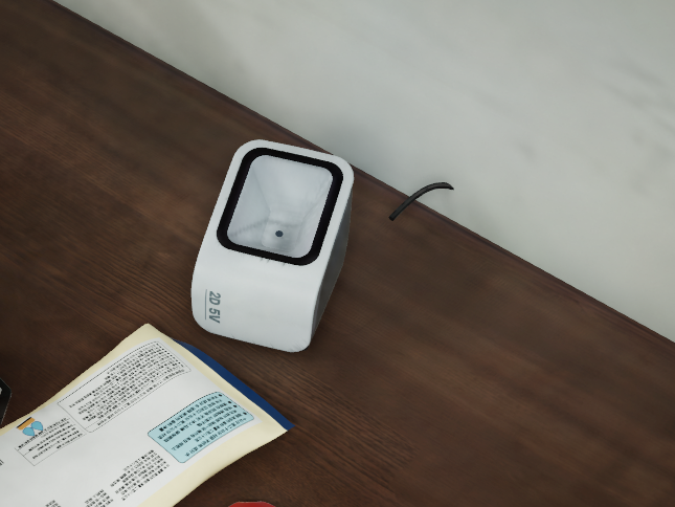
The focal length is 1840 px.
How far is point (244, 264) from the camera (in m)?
1.23
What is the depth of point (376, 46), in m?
1.32
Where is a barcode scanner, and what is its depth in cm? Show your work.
Location: (249, 287)
Opposite edges: (249, 342), (298, 146)
Size in pixels = √((298 - 249)² + (342 - 146)²) = 202 px
Physical size ≈ 13.9 cm
Distance from the camera = focal length · physical size / size in pixels = 1840 · 13.9 / 202 = 126.6 cm
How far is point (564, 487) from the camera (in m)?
1.18
